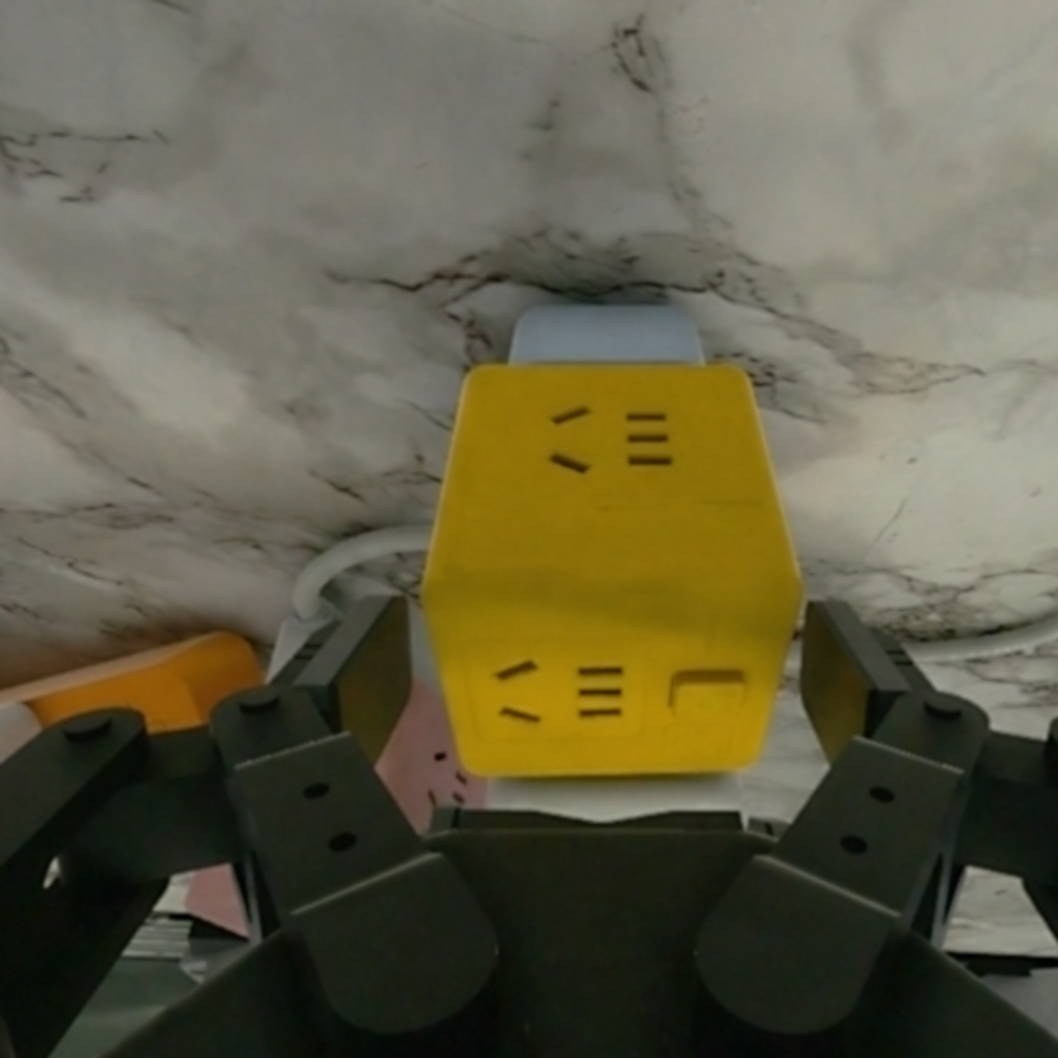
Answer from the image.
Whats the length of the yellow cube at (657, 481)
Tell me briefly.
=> The maximum extent of the yellow cube at (657, 481) is roughly 8.0 centimetres.
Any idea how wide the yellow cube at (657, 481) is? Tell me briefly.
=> The width of the yellow cube at (657, 481) is 5.7 centimetres.
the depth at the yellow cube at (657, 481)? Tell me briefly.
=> Measured from the camera, the yellow cube at (657, 481) is 13.2 centimetres away.
